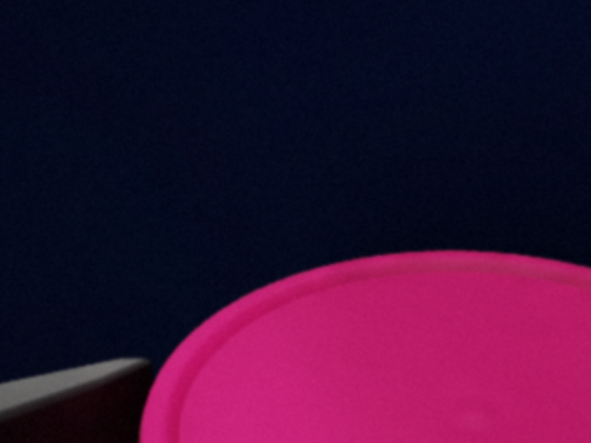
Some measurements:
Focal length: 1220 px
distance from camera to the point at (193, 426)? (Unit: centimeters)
8 centimeters.
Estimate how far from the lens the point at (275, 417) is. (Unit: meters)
0.08 meters.
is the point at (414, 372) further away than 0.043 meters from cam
Yes.
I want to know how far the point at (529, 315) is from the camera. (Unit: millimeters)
89 millimeters.
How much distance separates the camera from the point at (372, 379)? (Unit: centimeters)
8 centimeters.
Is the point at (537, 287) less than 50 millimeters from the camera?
No.
